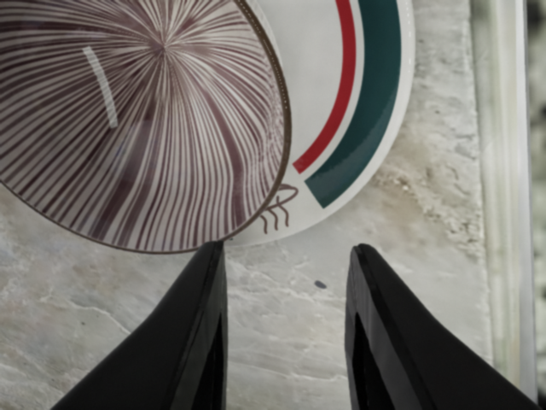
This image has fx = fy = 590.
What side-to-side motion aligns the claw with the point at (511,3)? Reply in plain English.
In the left-right direction, the point at (511,3) is displaced from the claw by 7.4 centimeters right.
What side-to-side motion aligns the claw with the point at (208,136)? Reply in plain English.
In the left-right direction, the point at (208,136) is displaced from the claw by 2.7 centimeters left.
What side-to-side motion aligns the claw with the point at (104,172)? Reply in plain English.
In the left-right direction, the point at (104,172) is displaced from the claw by 6.6 centimeters left.
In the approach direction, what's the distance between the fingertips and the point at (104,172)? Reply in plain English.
Looking down the gripper's axis, the fingertips are behind the point at (104,172) by 9.1 centimeters.
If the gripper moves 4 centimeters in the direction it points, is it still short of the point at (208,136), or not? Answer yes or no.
Yes.
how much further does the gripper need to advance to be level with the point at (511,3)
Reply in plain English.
The gripper's remaining advance to be level with the point at (511,3) is 10.0 centimeters.
